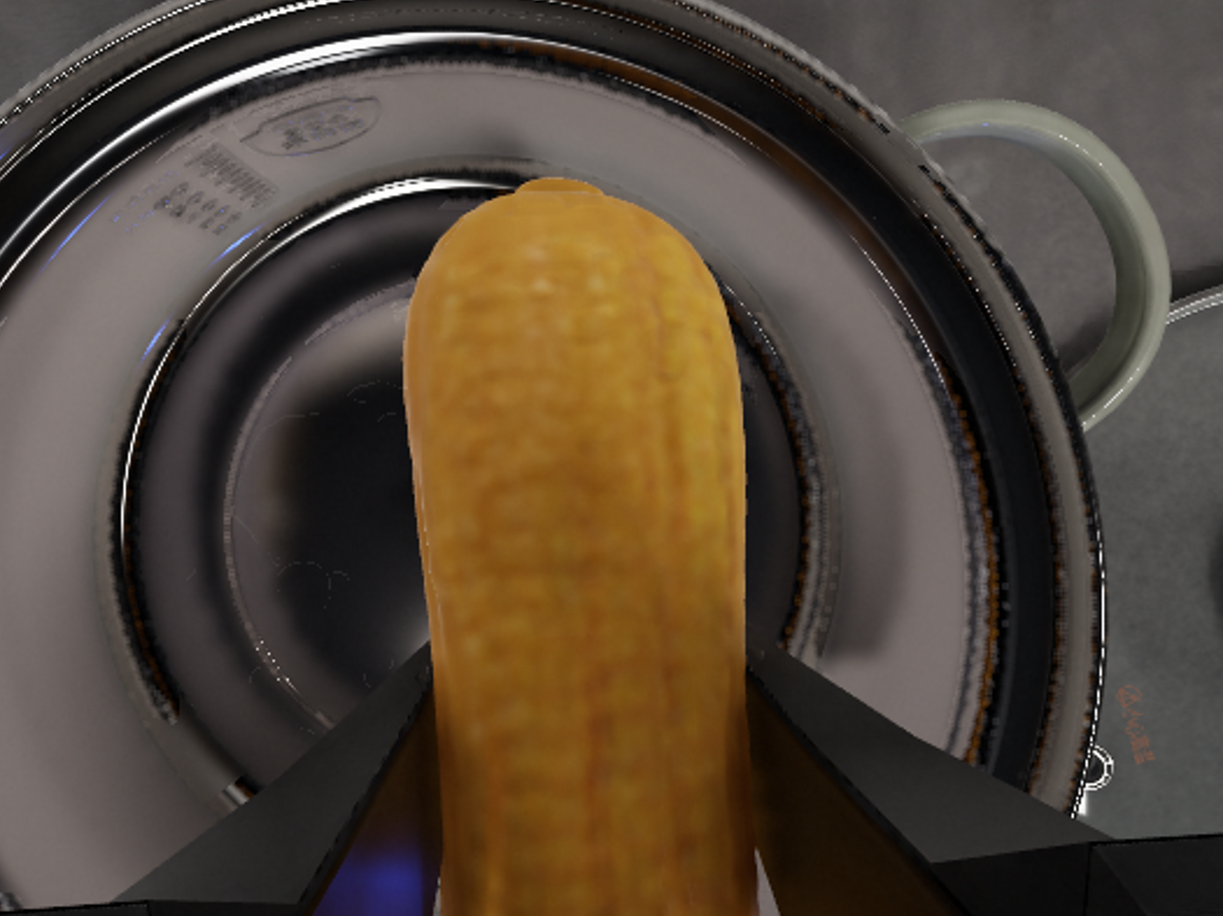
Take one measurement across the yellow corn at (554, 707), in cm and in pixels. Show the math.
Physical span ~ 3.4 cm
Edges: (435, 715), (745, 696)
Apparent span = sqrt((745 - 435)**2 + (715 - 696)**2) = 311 px
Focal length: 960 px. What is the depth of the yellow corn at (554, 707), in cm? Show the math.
Depth = focal length * physical span / apparent span = 960 * 3.4 / 311 = 10.5 cm
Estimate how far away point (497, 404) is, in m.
0.102
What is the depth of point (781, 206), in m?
0.191
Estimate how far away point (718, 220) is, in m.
0.228
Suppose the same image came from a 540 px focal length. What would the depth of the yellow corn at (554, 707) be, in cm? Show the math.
Depth = focal length * physical span / apparent span = 540 * 3.4 / 311 = 5.9 cm
